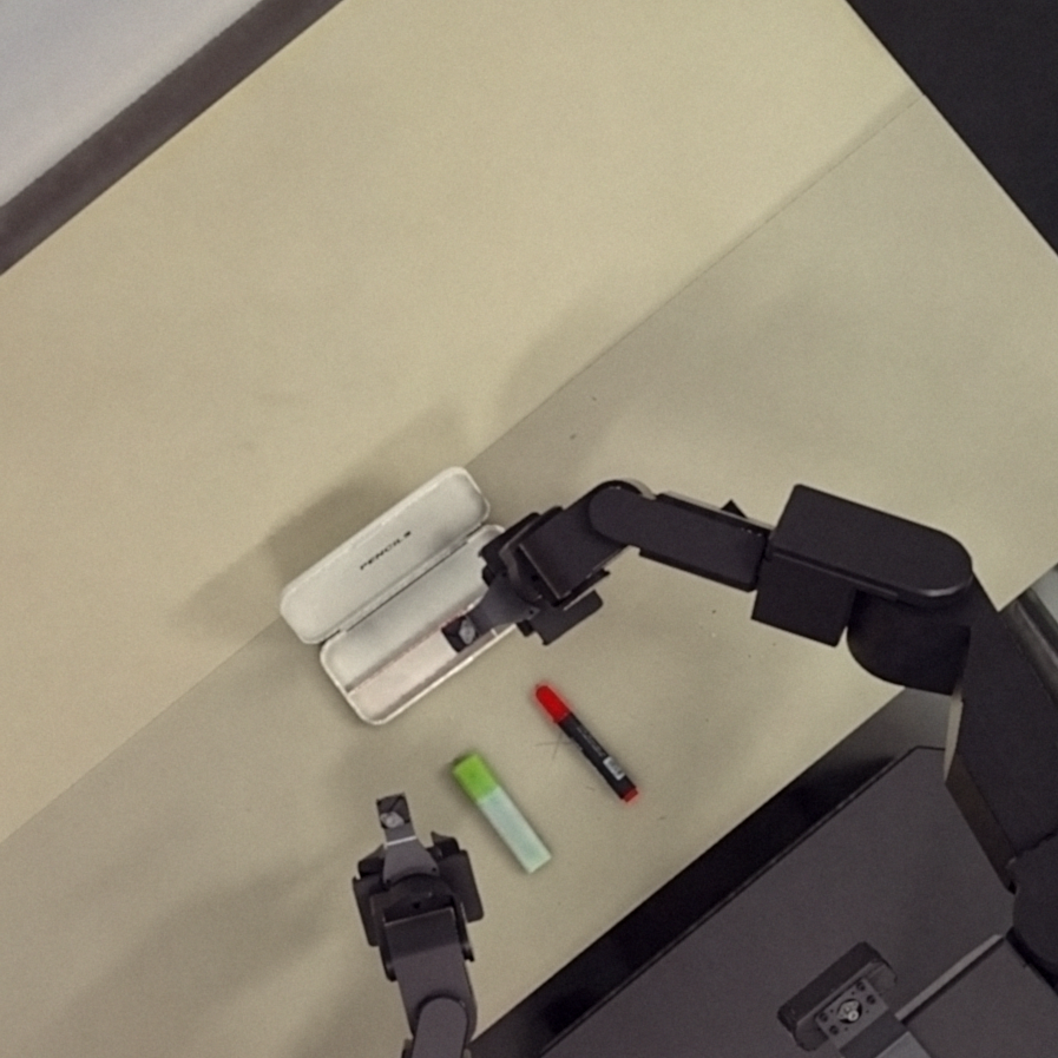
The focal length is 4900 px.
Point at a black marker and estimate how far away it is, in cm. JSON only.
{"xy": [613, 774], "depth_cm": 428.6}
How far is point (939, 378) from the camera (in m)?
4.328
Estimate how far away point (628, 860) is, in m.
4.299
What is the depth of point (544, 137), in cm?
434.4
